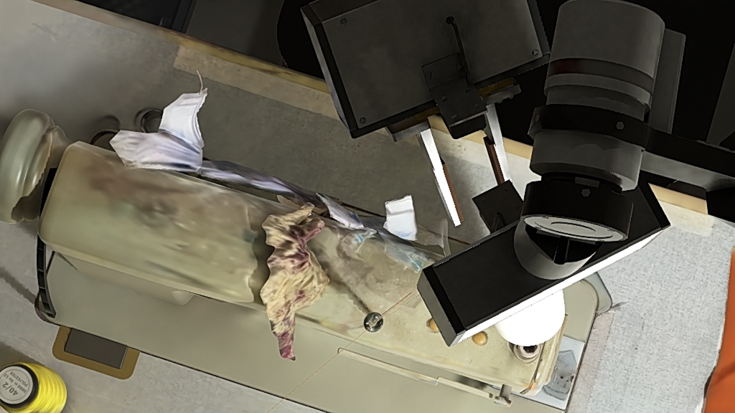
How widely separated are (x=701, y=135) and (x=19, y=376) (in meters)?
0.956

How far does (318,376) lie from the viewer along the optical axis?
157.5cm

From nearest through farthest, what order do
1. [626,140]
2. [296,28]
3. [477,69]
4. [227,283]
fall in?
[626,140], [477,69], [227,283], [296,28]

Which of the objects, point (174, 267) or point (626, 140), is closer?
point (626, 140)

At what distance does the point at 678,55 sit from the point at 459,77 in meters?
0.242

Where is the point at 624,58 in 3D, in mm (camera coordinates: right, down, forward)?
(129, -75, 894)

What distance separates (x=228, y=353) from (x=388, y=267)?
0.263 metres

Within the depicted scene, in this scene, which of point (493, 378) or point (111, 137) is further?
point (111, 137)

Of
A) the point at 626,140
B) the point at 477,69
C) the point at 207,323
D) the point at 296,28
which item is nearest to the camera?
the point at 626,140

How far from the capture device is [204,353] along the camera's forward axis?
1.577 metres

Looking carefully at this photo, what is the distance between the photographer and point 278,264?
4.450ft

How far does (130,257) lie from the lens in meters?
1.370

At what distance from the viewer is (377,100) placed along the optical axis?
114.6 centimetres

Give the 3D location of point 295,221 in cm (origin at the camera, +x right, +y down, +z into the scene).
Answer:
(-5.6, 1.2, 137.0)

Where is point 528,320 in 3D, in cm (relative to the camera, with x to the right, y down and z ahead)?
(10.8, 7.6, 118.7)

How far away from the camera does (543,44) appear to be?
3.799 ft

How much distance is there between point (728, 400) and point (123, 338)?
0.537m

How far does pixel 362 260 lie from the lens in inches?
53.98

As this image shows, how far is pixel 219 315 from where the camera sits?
1.583 meters

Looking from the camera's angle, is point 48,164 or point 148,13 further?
point 148,13

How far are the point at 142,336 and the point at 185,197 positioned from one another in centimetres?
24.1

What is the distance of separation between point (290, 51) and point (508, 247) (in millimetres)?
1092

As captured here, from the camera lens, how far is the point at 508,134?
81.88 inches
